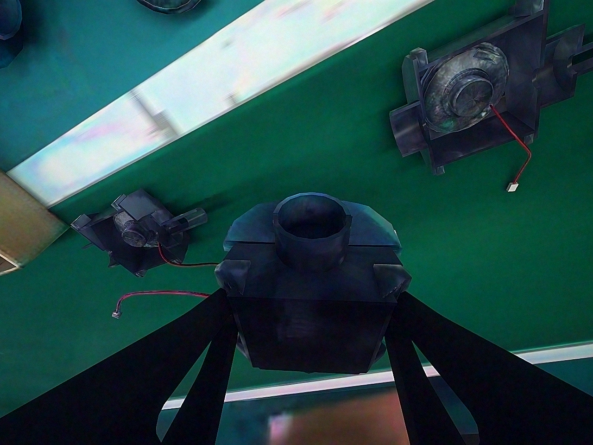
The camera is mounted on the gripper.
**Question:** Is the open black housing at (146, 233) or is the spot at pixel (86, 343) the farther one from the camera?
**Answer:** spot at pixel (86, 343)

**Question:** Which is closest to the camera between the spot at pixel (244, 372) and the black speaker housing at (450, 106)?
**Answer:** black speaker housing at (450, 106)

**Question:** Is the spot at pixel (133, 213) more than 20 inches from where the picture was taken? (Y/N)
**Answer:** N

